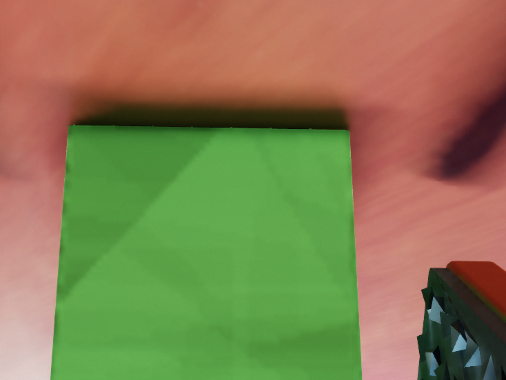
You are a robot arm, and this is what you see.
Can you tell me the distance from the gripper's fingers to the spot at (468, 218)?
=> 4.6 cm
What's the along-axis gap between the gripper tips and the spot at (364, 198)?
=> 1.7 cm
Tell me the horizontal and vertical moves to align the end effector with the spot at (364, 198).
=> Right 2.2 cm / up 1.3 cm
